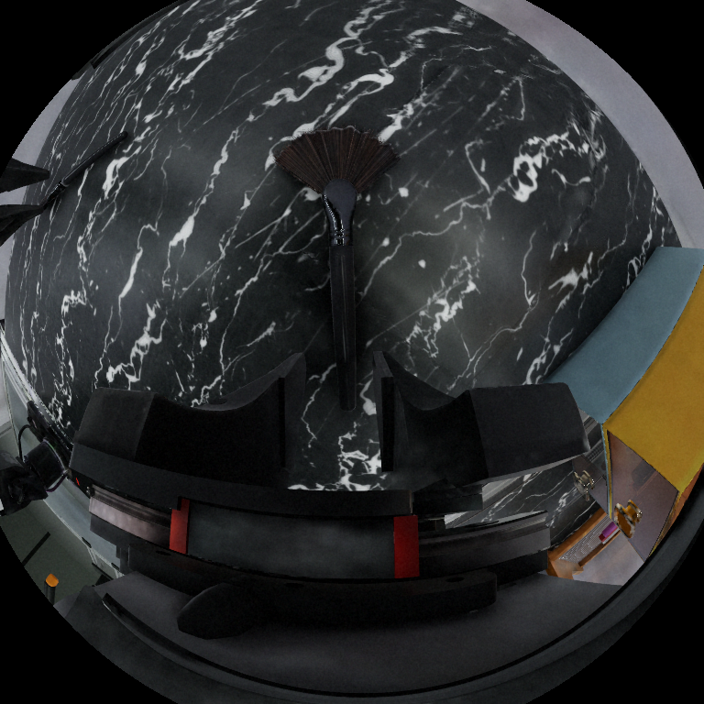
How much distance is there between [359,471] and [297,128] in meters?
0.265

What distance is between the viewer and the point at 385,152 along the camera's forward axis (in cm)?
13.9

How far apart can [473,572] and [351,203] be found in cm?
16.7

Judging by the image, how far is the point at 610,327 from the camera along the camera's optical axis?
0.505 feet

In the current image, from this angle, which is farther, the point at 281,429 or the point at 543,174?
the point at 543,174

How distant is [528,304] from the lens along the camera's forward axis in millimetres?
168

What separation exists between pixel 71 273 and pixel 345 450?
332mm

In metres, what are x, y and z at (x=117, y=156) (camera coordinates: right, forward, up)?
(-0.217, 0.134, 0.181)

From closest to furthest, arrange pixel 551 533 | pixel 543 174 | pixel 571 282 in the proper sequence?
pixel 543 174 → pixel 571 282 → pixel 551 533

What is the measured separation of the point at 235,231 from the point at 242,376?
0.103m

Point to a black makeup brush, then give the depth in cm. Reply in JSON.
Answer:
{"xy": [338, 164], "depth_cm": 13.7}

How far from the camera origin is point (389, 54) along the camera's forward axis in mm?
115

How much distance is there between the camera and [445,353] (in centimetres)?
18.0

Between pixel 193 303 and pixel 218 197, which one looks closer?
pixel 218 197

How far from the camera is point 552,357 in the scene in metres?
0.178

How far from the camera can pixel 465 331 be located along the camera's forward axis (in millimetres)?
175

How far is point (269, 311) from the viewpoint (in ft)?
0.571

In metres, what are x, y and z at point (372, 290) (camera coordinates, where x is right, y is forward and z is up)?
(0.013, 0.169, 0.039)
